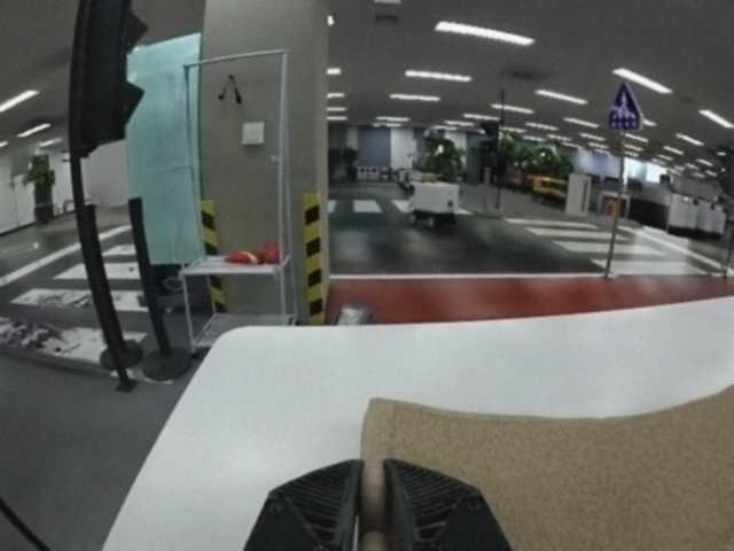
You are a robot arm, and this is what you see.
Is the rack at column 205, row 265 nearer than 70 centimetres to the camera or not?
No.

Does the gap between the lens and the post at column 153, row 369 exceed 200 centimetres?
No.

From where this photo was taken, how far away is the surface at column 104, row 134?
About 102.5 centimetres.

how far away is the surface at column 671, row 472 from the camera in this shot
About 14.3 centimetres from the camera.

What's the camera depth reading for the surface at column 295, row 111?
I'd estimate 166.6 centimetres.

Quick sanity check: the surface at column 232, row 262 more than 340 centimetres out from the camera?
No.

